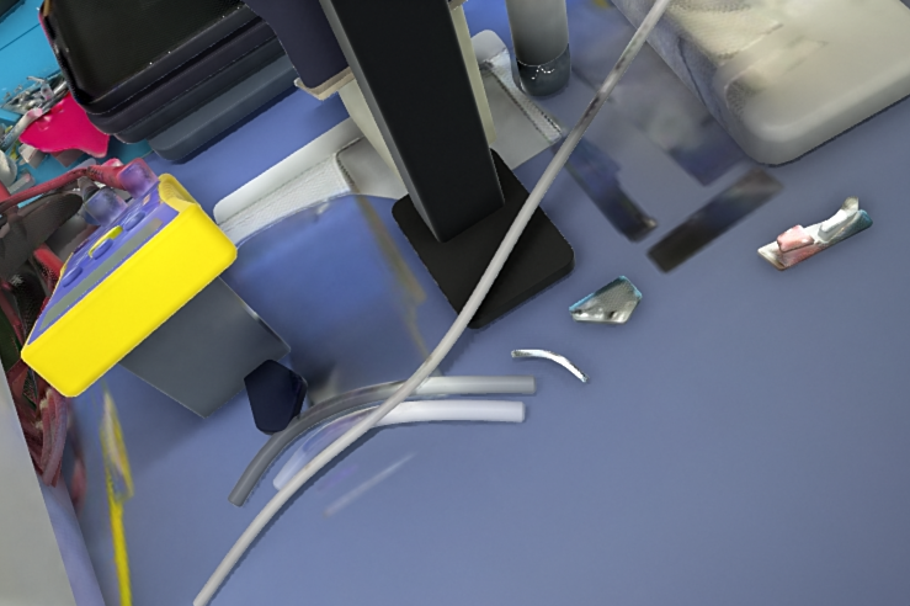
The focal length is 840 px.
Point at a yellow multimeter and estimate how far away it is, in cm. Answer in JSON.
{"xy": [157, 261], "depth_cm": 25.4}
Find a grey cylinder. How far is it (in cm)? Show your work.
Pixel: (535, 67)
Edge pixels: (513, 49), (568, 43)
Span in pixels = √((568 − 513)² + (49 − 43)²) = 55 px
Physical span ≈ 2.2 cm
Depth = focal length × physical span ÷ span in pixels = 840 × 2.2 ÷ 55 = 33.6 cm
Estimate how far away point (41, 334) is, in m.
0.256
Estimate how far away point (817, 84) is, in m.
0.298
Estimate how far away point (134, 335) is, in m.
0.260
